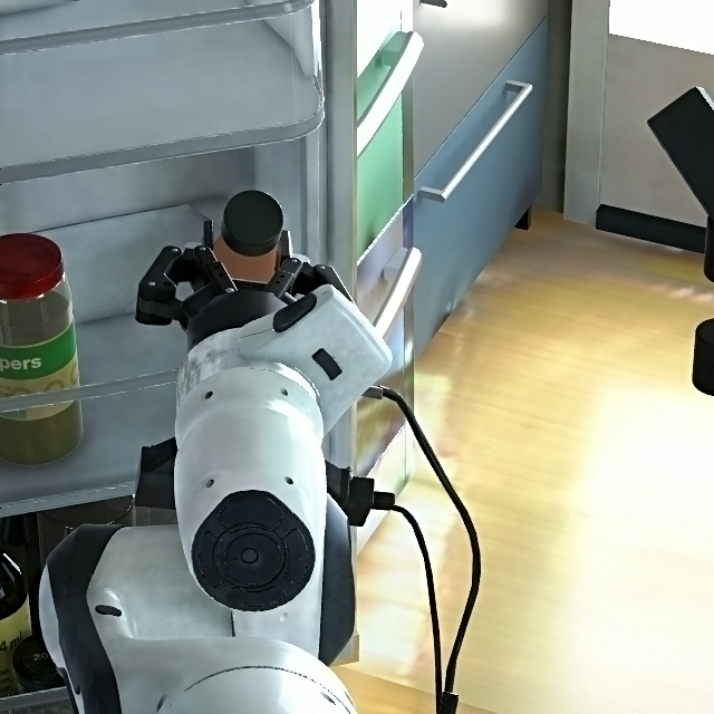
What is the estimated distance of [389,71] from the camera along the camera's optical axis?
3.263 metres

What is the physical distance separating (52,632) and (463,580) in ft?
6.937

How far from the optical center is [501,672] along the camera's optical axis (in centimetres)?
351.2

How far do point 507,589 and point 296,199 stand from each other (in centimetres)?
176.8

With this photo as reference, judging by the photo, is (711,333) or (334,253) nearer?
(711,333)

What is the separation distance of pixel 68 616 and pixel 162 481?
0.581ft

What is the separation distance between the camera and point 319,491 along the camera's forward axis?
1.533m

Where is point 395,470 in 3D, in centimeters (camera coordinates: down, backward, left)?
(15.4, -372.5, -5.2)

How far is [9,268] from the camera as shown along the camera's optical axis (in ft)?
6.078

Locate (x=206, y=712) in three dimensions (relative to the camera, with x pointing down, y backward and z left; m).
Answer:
(0.171, -1.314, 0.072)

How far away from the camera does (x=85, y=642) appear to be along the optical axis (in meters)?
1.475

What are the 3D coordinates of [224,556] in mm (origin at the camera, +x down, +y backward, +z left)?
(110, -1504, 73)

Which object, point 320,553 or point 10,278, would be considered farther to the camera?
point 10,278

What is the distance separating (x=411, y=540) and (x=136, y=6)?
6.240 ft

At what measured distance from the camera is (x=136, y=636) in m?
1.568

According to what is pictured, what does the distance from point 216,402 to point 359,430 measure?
1986 millimetres

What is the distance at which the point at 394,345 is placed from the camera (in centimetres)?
360.5

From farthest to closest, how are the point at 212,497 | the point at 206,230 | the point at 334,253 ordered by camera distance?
1. the point at 334,253
2. the point at 206,230
3. the point at 212,497

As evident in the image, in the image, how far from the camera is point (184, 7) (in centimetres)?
190.5

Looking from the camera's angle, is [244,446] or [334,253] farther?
[334,253]

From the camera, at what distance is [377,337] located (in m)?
1.621

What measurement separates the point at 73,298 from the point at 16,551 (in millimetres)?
202

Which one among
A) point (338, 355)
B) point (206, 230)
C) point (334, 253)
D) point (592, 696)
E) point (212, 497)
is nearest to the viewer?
point (212, 497)
